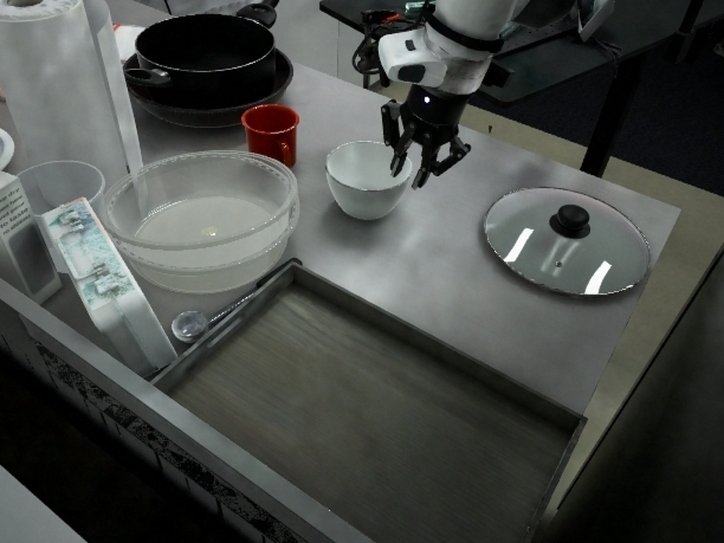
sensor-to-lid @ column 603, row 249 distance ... 86.2 centimeters
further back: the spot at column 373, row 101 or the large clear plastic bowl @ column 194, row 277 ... The spot at column 373, row 101
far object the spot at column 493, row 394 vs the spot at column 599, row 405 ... The spot at column 599, row 405
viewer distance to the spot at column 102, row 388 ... 68.0 centimeters
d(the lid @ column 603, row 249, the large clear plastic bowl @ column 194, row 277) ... 56.8 centimeters
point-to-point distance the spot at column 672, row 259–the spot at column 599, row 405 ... 82.7 centimeters
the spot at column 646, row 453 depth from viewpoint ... 62.3 centimeters
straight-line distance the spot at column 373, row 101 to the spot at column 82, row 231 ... 68.1 centimeters
